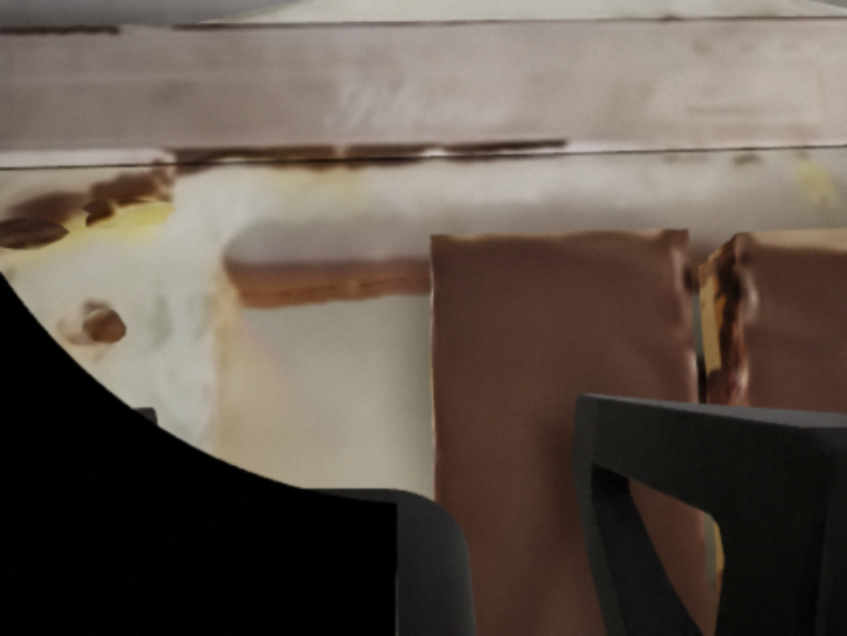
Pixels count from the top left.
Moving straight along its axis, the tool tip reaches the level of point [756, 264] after 3.3 cm.
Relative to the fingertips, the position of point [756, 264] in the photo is higher.
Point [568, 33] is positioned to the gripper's right.
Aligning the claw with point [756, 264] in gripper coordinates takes 7.6 cm to the right and 2.2 cm up.
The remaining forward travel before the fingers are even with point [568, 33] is 8.6 cm.
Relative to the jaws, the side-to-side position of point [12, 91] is 8.9 cm to the left.
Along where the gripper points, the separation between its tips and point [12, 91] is 7.8 cm.
